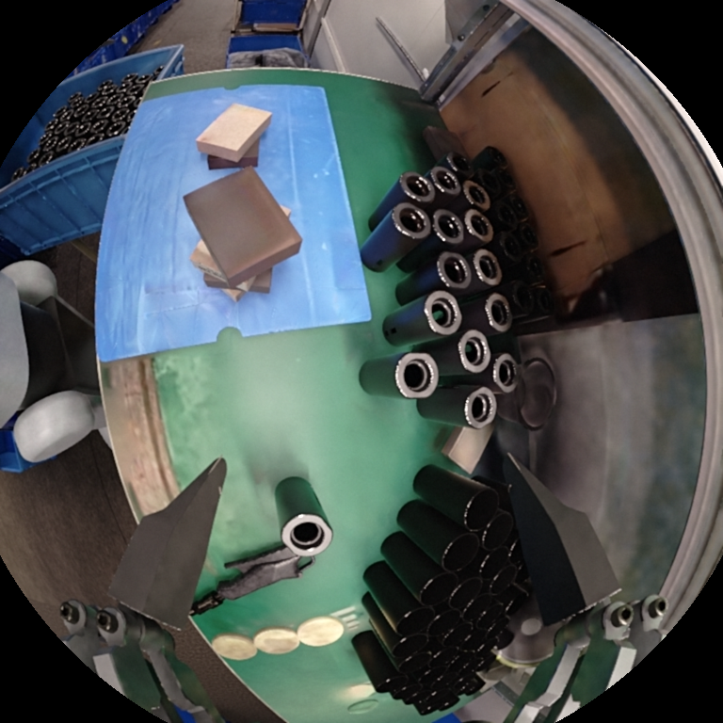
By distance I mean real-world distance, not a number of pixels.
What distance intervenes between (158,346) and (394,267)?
1.064 feet

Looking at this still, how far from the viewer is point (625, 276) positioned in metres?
0.25

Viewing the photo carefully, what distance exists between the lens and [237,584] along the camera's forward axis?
0.26 m

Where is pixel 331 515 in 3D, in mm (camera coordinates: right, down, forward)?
(-38, 199, 327)

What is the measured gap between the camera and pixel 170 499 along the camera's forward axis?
26.2 cm

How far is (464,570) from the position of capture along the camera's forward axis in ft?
0.91

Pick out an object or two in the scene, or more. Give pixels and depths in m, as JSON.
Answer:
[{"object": "black air blow gun", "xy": [281, 568], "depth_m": 0.278}, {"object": "sanding sponge", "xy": [217, 138], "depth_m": 0.253}, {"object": "black hollow cylinder", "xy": [429, 486], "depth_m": 0.329}]

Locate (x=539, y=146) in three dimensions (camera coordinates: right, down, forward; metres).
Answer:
(0.291, -0.351, 0.300)

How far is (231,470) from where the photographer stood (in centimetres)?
29.2

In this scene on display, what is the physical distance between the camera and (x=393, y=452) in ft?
1.19

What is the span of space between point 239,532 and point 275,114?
2.064 feet

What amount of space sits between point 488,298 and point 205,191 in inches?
12.66

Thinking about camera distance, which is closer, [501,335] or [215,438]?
[215,438]

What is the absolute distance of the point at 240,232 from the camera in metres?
0.22

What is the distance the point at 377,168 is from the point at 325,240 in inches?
6.95

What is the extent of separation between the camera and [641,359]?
262mm

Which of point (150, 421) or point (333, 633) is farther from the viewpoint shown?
point (333, 633)
